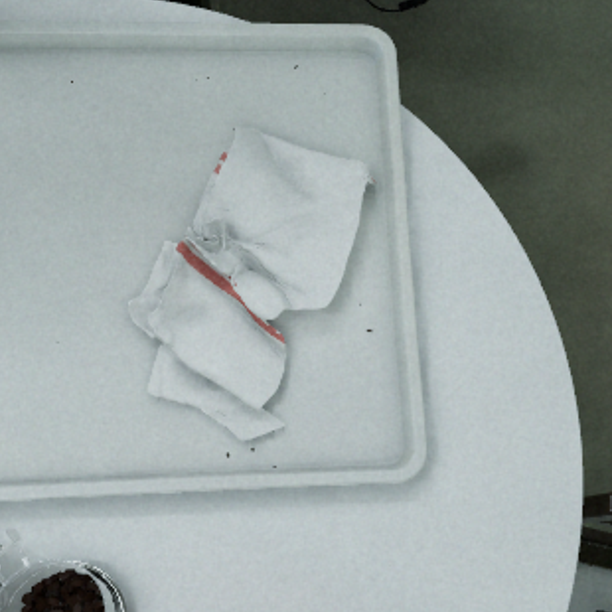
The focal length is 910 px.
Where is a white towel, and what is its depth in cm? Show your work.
Pixel: (277, 261)
Edge pixels: (191, 404), (292, 144)
Apparent size = √((292 − 191)² + (404 − 144)²) = 279 px
Real size ≈ 26.2 cm
Depth = focal length × real size / apparent size = 910 × 26.2 / 279 = 85.5 cm
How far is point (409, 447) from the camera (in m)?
0.802
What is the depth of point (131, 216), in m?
0.843
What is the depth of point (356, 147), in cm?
88.9
